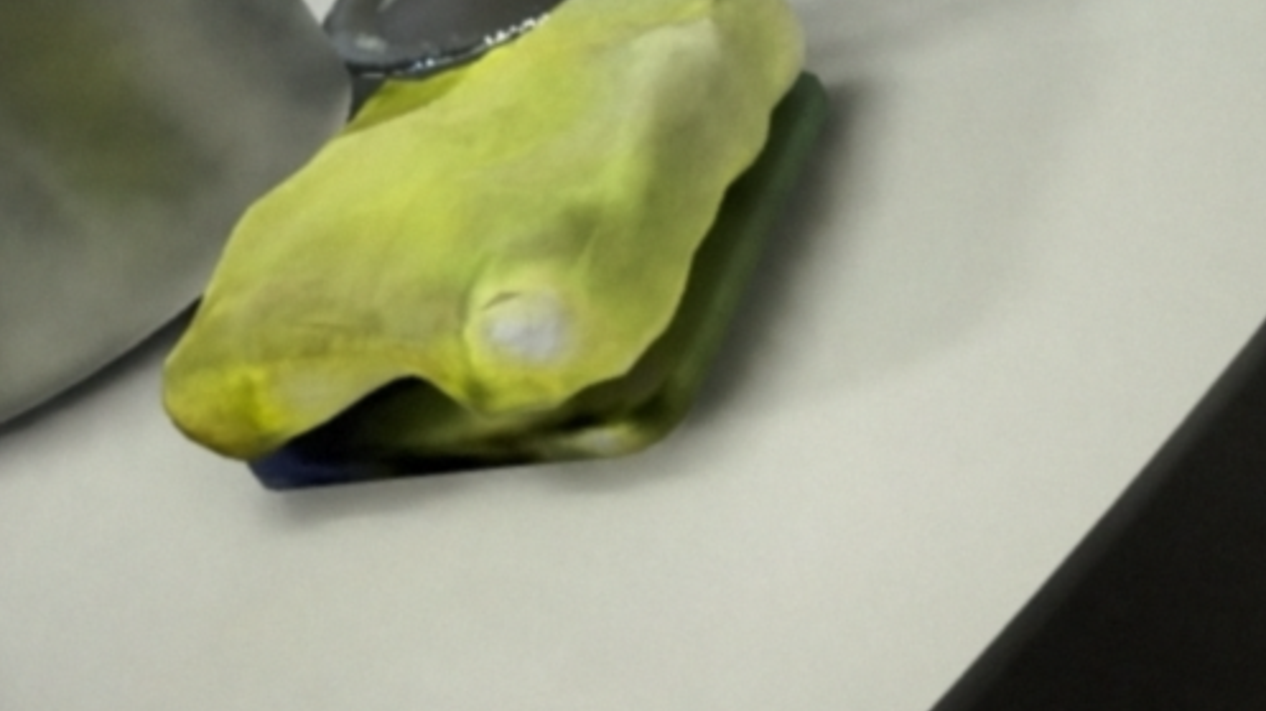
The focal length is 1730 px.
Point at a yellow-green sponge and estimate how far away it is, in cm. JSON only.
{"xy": [676, 133], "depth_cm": 15.1}
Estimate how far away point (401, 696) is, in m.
0.13
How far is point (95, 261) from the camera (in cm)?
21.2
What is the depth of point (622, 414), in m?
0.14
